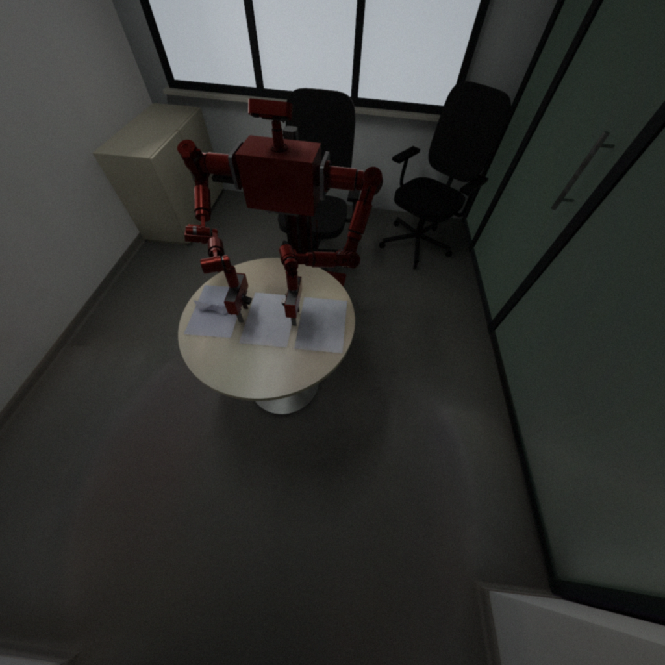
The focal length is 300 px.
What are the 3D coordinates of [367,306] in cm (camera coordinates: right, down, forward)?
(27.3, -19.8, 229.0)

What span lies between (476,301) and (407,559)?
1.810m

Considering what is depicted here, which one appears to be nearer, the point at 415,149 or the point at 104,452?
the point at 104,452

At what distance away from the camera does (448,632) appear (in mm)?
1275

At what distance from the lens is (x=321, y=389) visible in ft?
6.203

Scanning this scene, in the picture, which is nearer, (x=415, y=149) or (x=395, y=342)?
(x=395, y=342)

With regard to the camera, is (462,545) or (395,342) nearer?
(462,545)

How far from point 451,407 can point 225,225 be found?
8.149 ft

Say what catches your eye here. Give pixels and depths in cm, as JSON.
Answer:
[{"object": "white paper sheet", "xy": [319, 317], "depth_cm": 135.4}]

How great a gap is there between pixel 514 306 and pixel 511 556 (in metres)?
1.369

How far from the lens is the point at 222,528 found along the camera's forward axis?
4.794 feet

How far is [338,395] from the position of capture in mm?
1874

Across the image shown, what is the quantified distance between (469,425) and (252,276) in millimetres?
1513

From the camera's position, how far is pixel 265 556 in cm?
140.4

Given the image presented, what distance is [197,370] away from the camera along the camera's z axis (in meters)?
1.190

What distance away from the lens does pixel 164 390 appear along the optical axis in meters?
1.859

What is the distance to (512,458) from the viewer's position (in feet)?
5.529

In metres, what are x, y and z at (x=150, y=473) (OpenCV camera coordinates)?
(-0.973, 0.757, 1.591)
